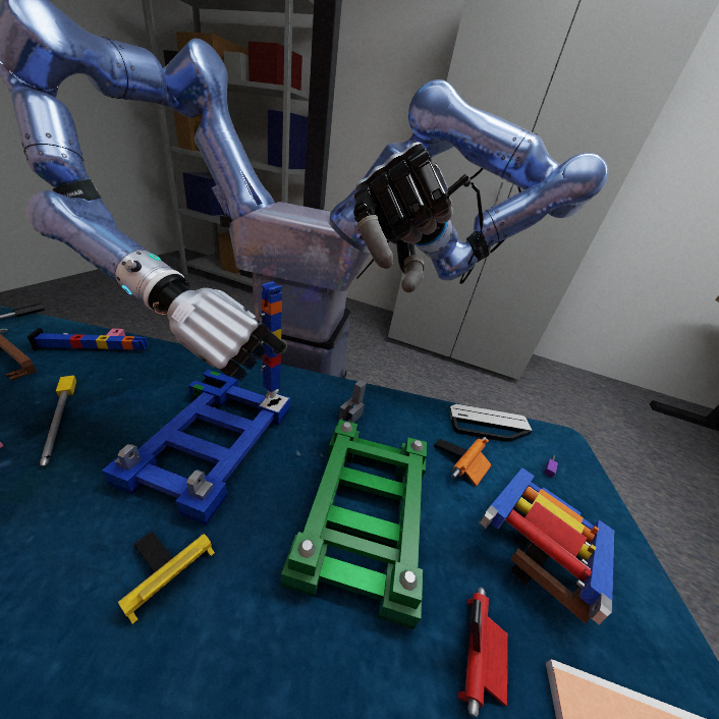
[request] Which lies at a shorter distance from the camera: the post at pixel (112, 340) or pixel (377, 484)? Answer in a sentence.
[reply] Comparing the post at pixel (112, 340) with pixel (377, 484), the nearer to the camera is pixel (377, 484).
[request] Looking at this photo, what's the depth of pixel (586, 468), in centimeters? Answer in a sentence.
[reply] The camera depth at pixel (586, 468) is 59.3 cm.
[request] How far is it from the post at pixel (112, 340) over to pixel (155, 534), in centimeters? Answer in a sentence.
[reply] The real-world distance between the post at pixel (112, 340) and pixel (155, 534) is approximately 44.1 cm.
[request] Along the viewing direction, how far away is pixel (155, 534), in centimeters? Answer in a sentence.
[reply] The camera sees pixel (155, 534) at a depth of 38.6 cm.
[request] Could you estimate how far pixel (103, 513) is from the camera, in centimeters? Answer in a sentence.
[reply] From the viewpoint of this photo, pixel (103, 513) is 39.5 cm away.
